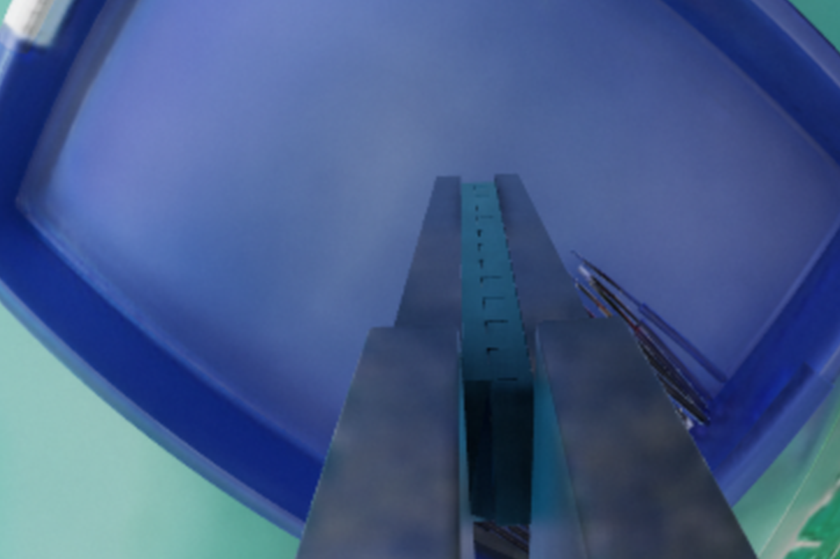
- the blue tray seen at [219, 96] left-right relation to gripper: left
- lateral correction for the thin black sleeved wires seen at [671, 369] (cm): right: 5.0
- the blue tray seen at [219, 96] above/below tool axis (wrist cam) (cm): up: 1.5
- TCP lateral offset to pixel [739, 117] (cm): right: 6.5
- fingertip approach offset of the blue tray seen at [219, 96] (cm): 5.0
- EE-frame vertical error the thin black sleeved wires seen at [671, 369] (cm): down: 5.3
- the thin black sleeved wires seen at [671, 369] ahead of fingertips along the approach axis (cm): 3.1
